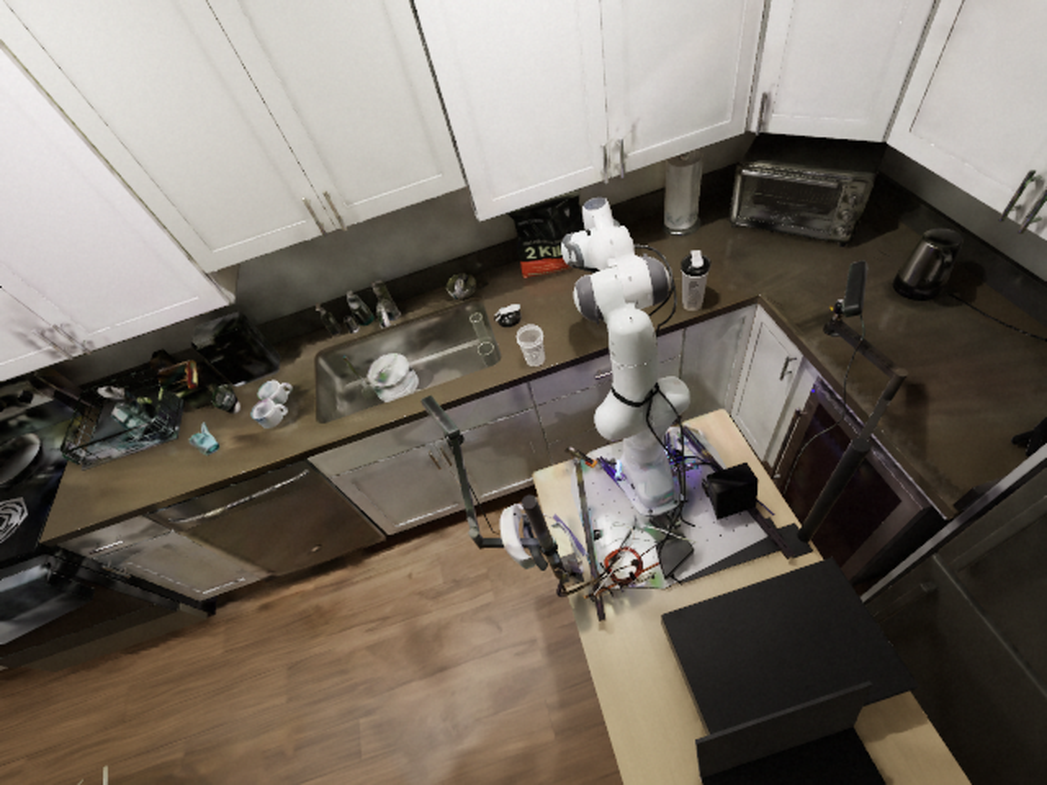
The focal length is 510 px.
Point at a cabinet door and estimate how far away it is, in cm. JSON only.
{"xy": [521, 64], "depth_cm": 134.7}
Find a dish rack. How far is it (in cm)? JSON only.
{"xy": [131, 414], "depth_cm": 194.8}
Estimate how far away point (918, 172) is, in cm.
178.8
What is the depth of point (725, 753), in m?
1.05
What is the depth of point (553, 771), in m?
1.87
